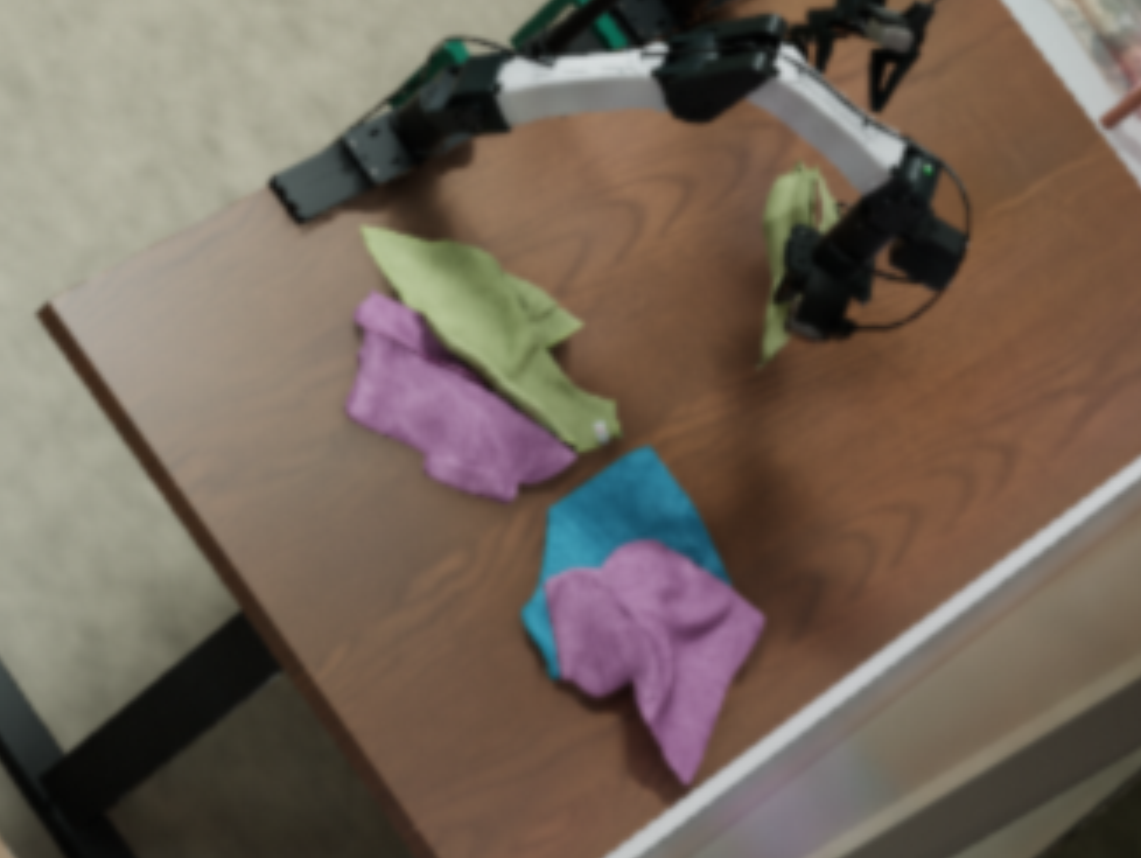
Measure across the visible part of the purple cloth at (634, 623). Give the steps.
Actual size ≈ 22.2 cm
Opposite edges: (571, 568), (723, 699)
Size in pixels = √((723 - 571)² + (699 - 568)²) = 201 px
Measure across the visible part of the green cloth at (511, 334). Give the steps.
Actual size ≈ 33.2 cm
Opposite edges: (385, 231), (615, 419)
Size in pixels = √((615 - 385)² + (419 - 231)²) = 297 px
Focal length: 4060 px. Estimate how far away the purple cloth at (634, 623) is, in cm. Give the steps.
Depth = focal length × actual size / size in pixels = 4060 × 22.2 / 201 = 448.4 cm
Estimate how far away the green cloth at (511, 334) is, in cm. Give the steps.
Depth = focal length × actual size / size in pixels = 4060 × 33.2 / 297 = 453.8 cm
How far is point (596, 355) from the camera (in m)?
4.57
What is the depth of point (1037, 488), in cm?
482.1
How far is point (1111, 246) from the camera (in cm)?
509.7
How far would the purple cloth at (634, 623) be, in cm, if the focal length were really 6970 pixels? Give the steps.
Depth = focal length × actual size / size in pixels = 6970 × 22.2 / 201 = 769.8 cm
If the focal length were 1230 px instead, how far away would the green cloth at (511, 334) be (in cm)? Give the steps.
Depth = focal length × actual size / size in pixels = 1230 × 33.2 / 297 = 137.5 cm
